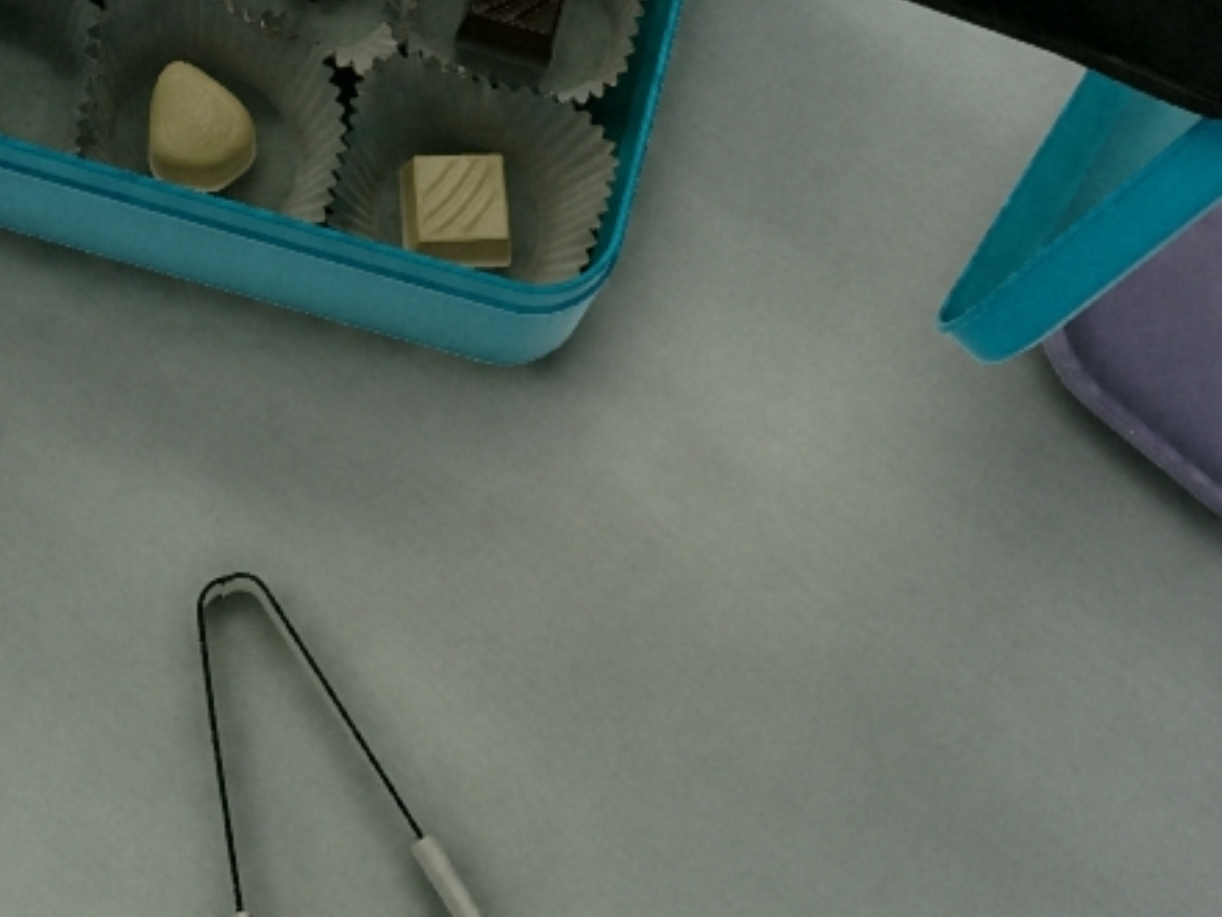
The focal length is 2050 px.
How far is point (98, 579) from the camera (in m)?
0.49
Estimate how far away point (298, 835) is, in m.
0.48
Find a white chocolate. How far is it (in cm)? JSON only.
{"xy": [204, 112], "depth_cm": 49.7}
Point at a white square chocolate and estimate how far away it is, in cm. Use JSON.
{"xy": [462, 204], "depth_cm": 50.2}
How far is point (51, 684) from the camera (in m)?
0.48
